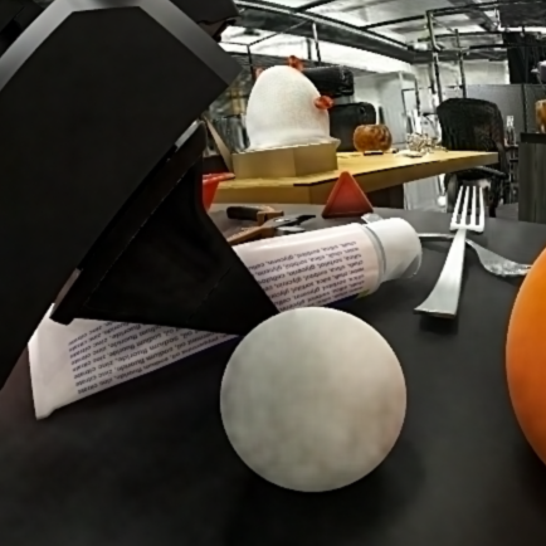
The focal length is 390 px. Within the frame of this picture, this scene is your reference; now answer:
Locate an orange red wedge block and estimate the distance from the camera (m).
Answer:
(345, 191), 0.341 m

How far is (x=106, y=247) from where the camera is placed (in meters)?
0.079

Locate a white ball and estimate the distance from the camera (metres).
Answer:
(316,409), 0.060 metres

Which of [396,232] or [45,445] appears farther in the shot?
[396,232]

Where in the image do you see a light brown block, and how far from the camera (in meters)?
(311, 162), 0.517 meters

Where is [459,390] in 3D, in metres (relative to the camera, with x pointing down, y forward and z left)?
(0.034, 0.103, -0.056)

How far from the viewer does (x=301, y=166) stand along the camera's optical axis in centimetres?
50.7

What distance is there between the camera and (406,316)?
6.02 inches

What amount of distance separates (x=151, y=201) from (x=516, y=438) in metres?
0.106

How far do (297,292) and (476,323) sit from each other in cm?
7.3

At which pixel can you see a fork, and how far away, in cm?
(445, 288), 16.5 cm

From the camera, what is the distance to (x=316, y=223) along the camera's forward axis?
34.4 centimetres

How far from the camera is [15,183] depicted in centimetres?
3.8

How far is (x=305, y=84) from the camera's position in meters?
0.657

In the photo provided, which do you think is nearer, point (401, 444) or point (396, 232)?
point (401, 444)

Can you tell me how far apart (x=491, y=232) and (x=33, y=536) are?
0.312 meters

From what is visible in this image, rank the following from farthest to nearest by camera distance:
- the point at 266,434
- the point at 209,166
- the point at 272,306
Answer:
the point at 209,166 > the point at 272,306 > the point at 266,434

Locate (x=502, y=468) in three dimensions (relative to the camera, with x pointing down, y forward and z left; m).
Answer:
(0.045, 0.072, -0.055)

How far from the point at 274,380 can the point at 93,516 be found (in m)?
0.061

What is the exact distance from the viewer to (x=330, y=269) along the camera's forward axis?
0.150 metres

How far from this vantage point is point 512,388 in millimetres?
64
